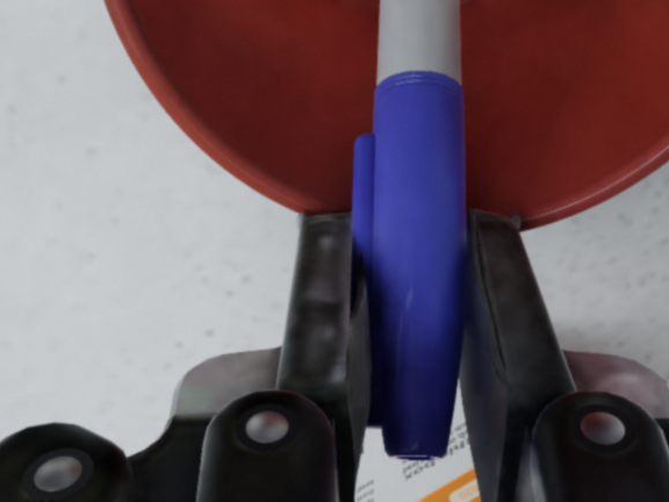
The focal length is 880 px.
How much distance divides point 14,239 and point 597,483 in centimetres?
18.7

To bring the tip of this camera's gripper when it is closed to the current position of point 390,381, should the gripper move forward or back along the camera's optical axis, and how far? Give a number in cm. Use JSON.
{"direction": "back", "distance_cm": 2.0}

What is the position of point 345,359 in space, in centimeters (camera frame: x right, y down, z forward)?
(0.1, 1.2, 9.3)

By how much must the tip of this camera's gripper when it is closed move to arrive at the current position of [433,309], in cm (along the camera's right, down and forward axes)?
(0.1, 0.3, -1.9)

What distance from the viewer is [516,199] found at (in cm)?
12.7

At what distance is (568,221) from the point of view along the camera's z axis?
223mm

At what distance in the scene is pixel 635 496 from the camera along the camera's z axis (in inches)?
2.95

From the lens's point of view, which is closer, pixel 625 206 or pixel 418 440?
pixel 418 440

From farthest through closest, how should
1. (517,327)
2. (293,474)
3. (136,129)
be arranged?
(136,129)
(517,327)
(293,474)

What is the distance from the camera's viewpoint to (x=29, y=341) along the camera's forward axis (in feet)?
0.807

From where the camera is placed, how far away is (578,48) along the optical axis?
0.149 metres

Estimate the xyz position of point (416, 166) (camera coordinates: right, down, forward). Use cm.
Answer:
(1.1, -1.1, 11.3)

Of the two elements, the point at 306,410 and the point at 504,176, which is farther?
the point at 504,176

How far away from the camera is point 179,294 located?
0.777 feet

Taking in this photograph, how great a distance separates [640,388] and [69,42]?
0.154 m

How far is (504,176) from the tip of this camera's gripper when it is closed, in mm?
22

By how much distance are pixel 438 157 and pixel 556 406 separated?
0.041 metres

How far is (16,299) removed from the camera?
23.9 cm

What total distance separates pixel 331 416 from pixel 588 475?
0.089 ft

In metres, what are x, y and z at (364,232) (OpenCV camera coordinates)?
(0.004, -0.002, 0.115)

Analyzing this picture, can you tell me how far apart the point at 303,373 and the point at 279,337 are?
6.00 inches

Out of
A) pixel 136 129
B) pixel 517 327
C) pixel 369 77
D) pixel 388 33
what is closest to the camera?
pixel 517 327

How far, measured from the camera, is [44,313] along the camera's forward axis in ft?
0.791

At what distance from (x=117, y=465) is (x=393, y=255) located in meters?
0.045

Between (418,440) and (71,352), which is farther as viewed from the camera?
(71,352)

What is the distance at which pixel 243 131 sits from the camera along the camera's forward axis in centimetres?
12.5

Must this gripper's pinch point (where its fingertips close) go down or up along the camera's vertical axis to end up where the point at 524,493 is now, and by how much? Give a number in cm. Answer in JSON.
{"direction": "down", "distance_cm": 2.1}
